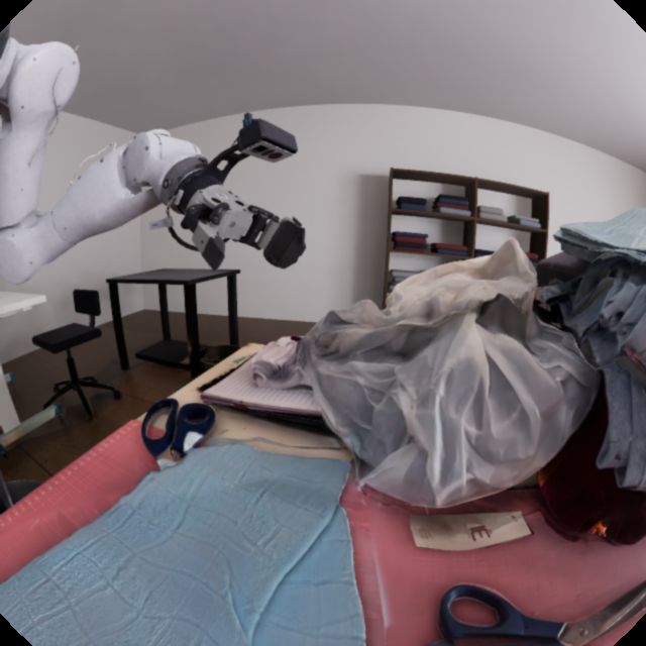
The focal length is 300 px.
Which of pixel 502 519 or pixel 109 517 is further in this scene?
pixel 502 519

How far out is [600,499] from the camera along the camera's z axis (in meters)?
0.119

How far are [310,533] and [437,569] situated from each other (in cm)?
9.9

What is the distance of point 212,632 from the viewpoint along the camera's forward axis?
0.097m

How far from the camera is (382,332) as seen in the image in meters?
0.273

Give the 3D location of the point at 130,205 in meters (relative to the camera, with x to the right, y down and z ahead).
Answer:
(-0.264, -0.161, 0.330)

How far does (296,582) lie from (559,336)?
30.4 centimetres

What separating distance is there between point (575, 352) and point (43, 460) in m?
1.943

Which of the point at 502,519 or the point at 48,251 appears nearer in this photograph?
the point at 502,519

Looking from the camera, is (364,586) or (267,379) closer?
(364,586)

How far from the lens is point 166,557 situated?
0.471ft

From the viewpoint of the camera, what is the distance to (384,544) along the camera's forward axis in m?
0.180

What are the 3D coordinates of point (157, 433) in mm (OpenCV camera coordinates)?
(-192, 129, 296)

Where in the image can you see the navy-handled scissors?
[183,437]

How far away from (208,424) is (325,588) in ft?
0.718

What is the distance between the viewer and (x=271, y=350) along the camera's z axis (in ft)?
1.301

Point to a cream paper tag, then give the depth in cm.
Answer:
(486, 528), 17.9 cm

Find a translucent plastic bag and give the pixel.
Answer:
[478,421]

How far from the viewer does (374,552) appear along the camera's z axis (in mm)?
173

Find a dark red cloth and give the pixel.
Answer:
[574, 476]

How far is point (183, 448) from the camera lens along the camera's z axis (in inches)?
10.23
